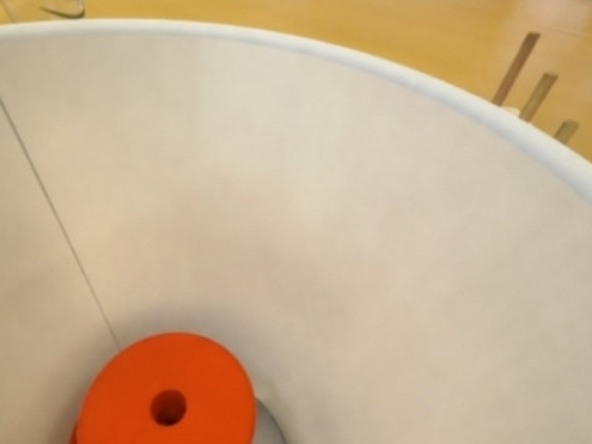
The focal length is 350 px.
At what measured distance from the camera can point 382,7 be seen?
55.0 cm

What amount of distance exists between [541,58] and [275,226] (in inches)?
18.52

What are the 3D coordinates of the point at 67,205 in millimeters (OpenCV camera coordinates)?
(-44, -3, 61)

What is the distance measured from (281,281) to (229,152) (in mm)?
31

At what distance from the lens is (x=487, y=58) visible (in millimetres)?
426

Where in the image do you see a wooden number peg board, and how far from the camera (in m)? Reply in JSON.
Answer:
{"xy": [520, 59], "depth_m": 0.265}

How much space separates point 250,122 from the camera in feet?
0.205

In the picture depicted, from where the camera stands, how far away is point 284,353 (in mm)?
89

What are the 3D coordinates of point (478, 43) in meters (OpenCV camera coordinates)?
(0.196, -0.195, 0.458)

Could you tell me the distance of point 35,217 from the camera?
0.188 feet

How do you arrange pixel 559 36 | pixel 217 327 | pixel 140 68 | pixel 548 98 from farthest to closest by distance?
pixel 559 36 > pixel 548 98 > pixel 217 327 > pixel 140 68

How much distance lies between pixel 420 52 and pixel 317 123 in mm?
423

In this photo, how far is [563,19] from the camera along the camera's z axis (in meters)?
0.541

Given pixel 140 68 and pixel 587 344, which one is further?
pixel 140 68

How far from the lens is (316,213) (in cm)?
6.6

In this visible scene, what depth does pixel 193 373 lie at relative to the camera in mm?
73

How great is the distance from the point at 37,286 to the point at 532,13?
66.9cm

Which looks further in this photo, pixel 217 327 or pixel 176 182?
pixel 217 327
